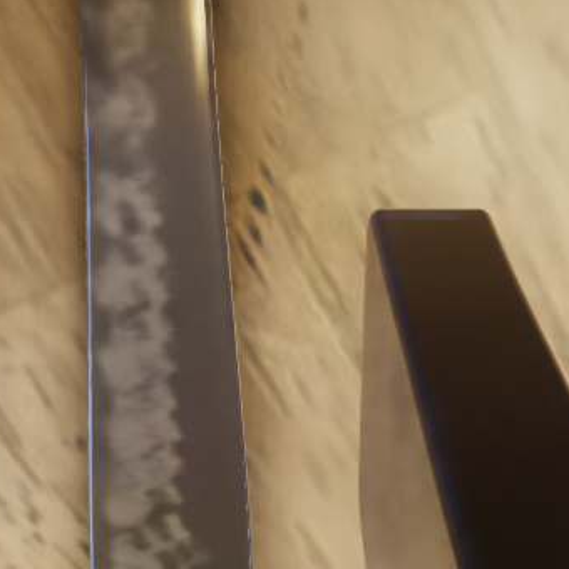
Robot: what's my move to the spot at pixel (47, 553) in my own frame, on all axes? Round it.
=> 2 cm to the left, then 5 cm down, then 4 cm forward
